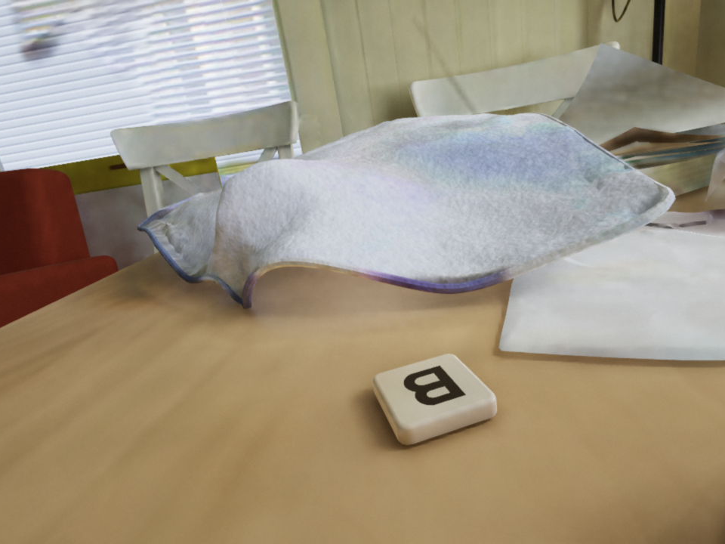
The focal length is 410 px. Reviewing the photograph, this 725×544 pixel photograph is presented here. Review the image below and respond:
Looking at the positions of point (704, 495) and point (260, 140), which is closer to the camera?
point (704, 495)

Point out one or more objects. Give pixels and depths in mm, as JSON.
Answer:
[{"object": "chair", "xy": [161, 149], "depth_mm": 958}, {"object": "letter tile", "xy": [423, 404], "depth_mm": 72}]

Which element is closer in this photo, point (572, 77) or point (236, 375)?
point (236, 375)

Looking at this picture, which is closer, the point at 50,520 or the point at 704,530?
the point at 704,530

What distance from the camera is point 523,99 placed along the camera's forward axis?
89.2 centimetres

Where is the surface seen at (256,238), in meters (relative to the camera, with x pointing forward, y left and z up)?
(0.146, 0.038, 0.012)

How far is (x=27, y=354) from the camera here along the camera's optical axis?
14.1 cm

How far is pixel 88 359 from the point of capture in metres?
0.128

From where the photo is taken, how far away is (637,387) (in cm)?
7.3

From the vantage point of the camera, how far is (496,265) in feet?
0.398

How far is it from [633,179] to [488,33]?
3.494 feet

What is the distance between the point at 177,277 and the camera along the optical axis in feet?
0.692

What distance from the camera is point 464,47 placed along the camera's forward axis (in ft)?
3.321

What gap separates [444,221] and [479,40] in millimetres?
1051

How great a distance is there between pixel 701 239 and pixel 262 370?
14.5cm

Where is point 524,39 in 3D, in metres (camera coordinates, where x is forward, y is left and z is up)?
(0.997, -0.402, 0.576)

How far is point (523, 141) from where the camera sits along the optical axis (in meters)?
0.185

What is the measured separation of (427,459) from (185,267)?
6.38 inches
